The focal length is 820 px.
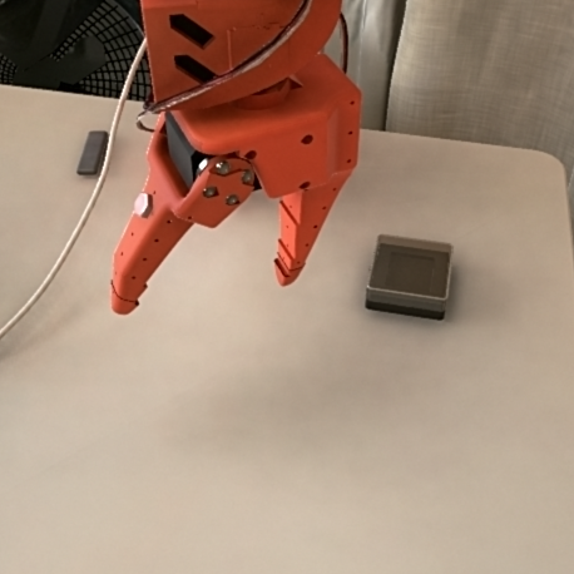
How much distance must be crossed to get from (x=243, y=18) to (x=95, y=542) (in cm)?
22.2

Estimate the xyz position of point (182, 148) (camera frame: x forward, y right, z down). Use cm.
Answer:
(28.5, -3.7, -4.8)

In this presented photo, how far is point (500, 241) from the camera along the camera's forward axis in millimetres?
480

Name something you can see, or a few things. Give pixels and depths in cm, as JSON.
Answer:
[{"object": "small black case", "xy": [399, 283], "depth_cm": 43.0}]

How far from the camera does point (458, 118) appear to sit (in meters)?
1.144

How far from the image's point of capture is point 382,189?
1.689ft

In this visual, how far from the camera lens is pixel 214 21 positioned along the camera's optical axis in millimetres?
251

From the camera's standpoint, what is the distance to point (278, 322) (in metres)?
0.434

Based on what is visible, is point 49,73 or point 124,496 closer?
point 124,496

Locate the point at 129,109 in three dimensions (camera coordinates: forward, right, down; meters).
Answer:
(0.583, -0.113, -0.127)

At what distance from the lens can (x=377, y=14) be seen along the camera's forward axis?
1.178m

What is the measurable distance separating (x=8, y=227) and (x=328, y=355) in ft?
0.708

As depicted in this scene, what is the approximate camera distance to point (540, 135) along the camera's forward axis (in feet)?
3.632

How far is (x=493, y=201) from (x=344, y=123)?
23.8 centimetres

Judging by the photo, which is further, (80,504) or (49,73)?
(49,73)

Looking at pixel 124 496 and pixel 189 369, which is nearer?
pixel 124 496

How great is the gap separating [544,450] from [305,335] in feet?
0.422

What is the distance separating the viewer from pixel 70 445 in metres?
0.379
